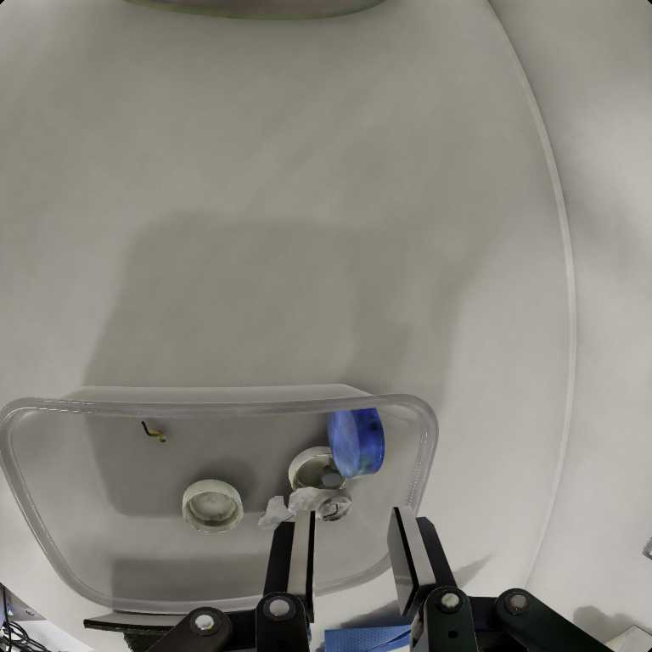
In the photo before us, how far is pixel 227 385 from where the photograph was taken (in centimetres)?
14.0

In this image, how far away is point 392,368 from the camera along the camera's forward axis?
0.554 ft

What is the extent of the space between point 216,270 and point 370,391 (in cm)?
10.0

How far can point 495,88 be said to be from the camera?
6.35 inches

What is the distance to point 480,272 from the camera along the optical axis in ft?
0.589

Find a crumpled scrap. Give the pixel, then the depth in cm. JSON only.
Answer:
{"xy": [324, 503], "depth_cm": 15.6}

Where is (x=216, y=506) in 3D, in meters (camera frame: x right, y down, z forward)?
(-0.059, 0.097, 0.144)

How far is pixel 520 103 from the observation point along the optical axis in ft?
0.564

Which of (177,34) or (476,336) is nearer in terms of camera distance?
(177,34)

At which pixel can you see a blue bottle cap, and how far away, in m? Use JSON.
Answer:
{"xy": [354, 436], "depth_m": 0.126}

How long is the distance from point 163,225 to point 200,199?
0.019 metres

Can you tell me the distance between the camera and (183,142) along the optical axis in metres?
0.112

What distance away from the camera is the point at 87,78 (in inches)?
3.36

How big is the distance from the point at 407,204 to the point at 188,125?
4.51 inches

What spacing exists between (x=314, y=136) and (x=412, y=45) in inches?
4.03

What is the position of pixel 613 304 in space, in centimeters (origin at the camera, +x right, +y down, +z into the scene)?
(24.0, -1.8, 18.6)

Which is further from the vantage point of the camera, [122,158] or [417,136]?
[417,136]

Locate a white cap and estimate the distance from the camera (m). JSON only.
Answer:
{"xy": [212, 499], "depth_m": 0.143}

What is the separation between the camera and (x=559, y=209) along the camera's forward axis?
202mm

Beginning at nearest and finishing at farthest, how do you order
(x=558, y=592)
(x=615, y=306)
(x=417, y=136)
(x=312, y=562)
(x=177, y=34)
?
(x=312, y=562)
(x=177, y=34)
(x=417, y=136)
(x=615, y=306)
(x=558, y=592)
